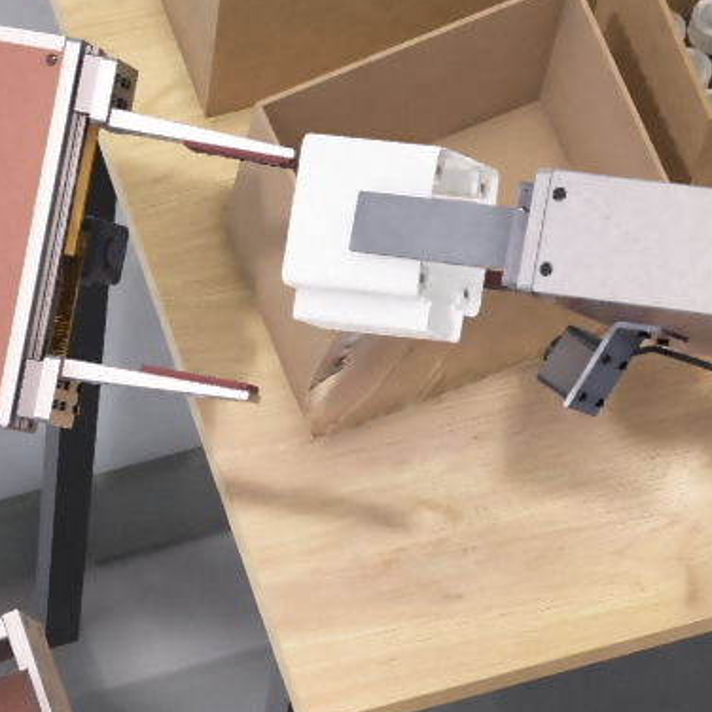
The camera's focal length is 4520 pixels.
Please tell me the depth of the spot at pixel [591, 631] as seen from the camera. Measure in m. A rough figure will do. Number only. 1.9
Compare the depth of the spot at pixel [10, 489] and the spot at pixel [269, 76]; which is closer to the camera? spot at pixel [269, 76]
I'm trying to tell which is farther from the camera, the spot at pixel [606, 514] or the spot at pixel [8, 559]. spot at pixel [8, 559]
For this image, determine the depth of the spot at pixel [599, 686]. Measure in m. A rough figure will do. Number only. 2.8
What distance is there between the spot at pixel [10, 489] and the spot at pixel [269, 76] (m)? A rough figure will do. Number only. 0.7
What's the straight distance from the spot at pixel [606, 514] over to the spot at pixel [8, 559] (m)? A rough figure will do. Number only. 0.9
